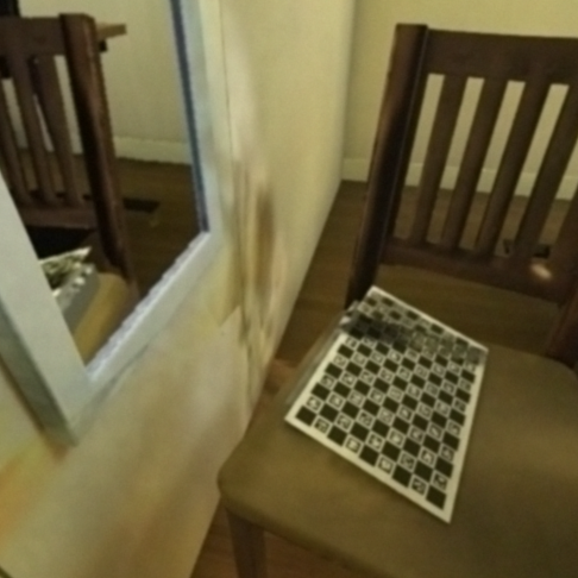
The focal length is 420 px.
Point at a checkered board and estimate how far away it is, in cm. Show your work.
Location: (383, 404)
Edges: (330, 349), (468, 437)
Apparent span = √((468 - 330)² + (437 - 349)²) = 164 px
True span ≈ 19.3 cm
Depth = focal length · true span / apparent span = 420 · 19.3 / 164 = 49.4 cm
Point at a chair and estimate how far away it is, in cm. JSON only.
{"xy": [513, 515], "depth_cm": 42.2}
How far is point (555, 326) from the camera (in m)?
0.598
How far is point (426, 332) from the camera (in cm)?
60.0
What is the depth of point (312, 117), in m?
1.311
